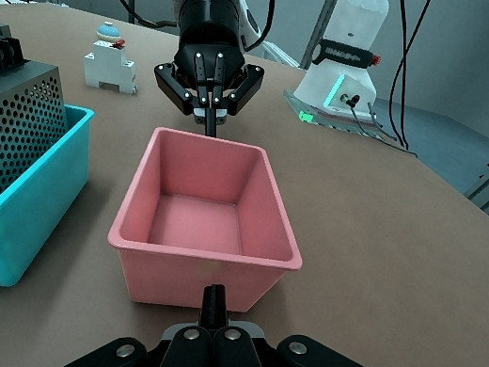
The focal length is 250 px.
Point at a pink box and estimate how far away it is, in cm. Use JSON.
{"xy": [198, 197], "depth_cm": 27.3}
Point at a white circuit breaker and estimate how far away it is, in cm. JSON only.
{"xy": [114, 69], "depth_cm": 44.1}
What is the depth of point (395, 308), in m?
0.223
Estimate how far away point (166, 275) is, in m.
0.147
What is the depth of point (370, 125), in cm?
61.9
